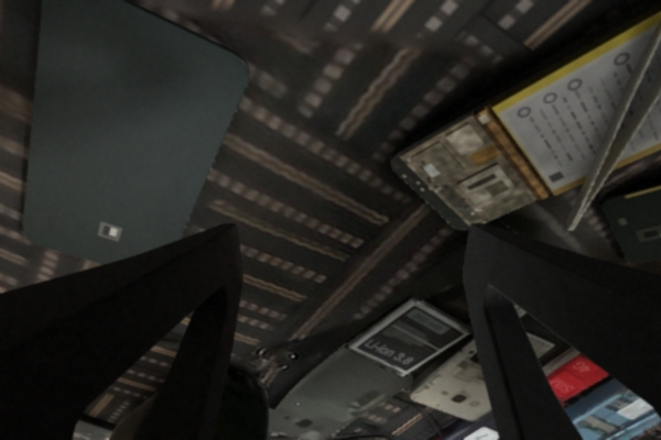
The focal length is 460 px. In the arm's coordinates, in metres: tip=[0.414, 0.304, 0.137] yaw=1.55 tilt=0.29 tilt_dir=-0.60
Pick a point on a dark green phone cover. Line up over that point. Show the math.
Dark green phone cover: at (86, 197)
Where the gripper would land: (391, 57)
Offset right in the picture ≈ -0.134 m
Offset up in the picture ≈ -0.066 m
Picture right, in the arm's axes = (cos(yaw), sin(yaw)) = (cos(1.55), sin(1.55)) = (0.021, 1.000)
Picture up, in the arm's axes = (-sin(yaw), cos(yaw)) = (-1.000, 0.021)
Move = offset right · picture right + offset up · picture up = -0.134 · (0.021, 1.000) + (-0.066) · (-1.000, 0.021) = (0.063, -0.135) m
Target = tip + move = (0.414, 0.304) + (0.063, -0.135) = (0.477, 0.169) m
Distance to move = √(0.063² + (-0.135)²) = 0.149 m
Lined up before moving (within 0.02 m)? 0.149 ≥ 0.02, so no
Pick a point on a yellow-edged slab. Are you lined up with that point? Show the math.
Yellow-edged slab: at (557, 154)
Where the gripper would land: (391, 57)
Offset right in the picture ≈ 0.073 m
Offset up in the picture ≈ -0.038 m
Picture right, in the arm's axes = (cos(yaw), sin(yaw)) = (cos(1.55), sin(1.55)) = (0.021, 1.000)
Picture up, in the arm's axes = (-sin(yaw), cos(yaw)) = (-1.000, 0.021)
Move = offset right · picture right + offset up · picture up = 0.073 · (0.021, 1.000) + (-0.038) · (-1.000, 0.021) = (0.040, 0.072) m
Target = tip + move = (0.414, 0.304) + (0.040, 0.072) = (0.454, 0.376) m
Distance to move = √(0.040² + 0.072²) = 0.082 m
Lined up (within 0.02 m)? 0.082 ≥ 0.02, so no
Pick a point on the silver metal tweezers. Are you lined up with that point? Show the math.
Silver metal tweezers: at (600, 162)
Where the gripper would land: (391, 57)
Offset right in the picture ≈ 0.088 m
Offset up in the picture ≈ -0.035 m
Picture right, in the arm's axes = (cos(yaw), sin(yaw)) = (cos(1.55), sin(1.55)) = (0.021, 1.000)
Picture up, in the arm's axes = (-sin(yaw), cos(yaw)) = (-1.000, 0.021)
Move = offset right · picture right + offset up · picture up = 0.088 · (0.021, 1.000) + (-0.035) · (-1.000, 0.021) = (0.037, 0.087) m
Target = tip + move = (0.414, 0.304) + (0.037, 0.087) = (0.451, 0.391) m
Distance to move = √(0.037² + 0.087²) = 0.095 m
Lined up (within 0.02 m)? 0.095 ≥ 0.02, so no
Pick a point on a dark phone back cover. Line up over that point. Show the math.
Dark phone back cover: at (645, 234)
Where the gripper would land: (391, 57)
Offset right in the picture ≈ 0.142 m
Offset up in the picture ≈ -0.100 m
Picture right, in the arm's axes = (cos(yaw), sin(yaw)) = (cos(1.55), sin(1.55)) = (0.021, 1.000)
Picture up, in the arm's axes = (-sin(yaw), cos(yaw)) = (-1.000, 0.021)
Move = offset right · picture right + offset up · picture up = 0.142 · (0.021, 1.000) + (-0.100) · (-1.000, 0.021) = (0.103, 0.140) m
Target = tip + move = (0.414, 0.304) + (0.103, 0.140) = (0.517, 0.444) m
Distance to move = √(0.103² + 0.140²) = 0.174 m
Lined up before moving (within 0.02 m)? 0.174 ≥ 0.02, so no
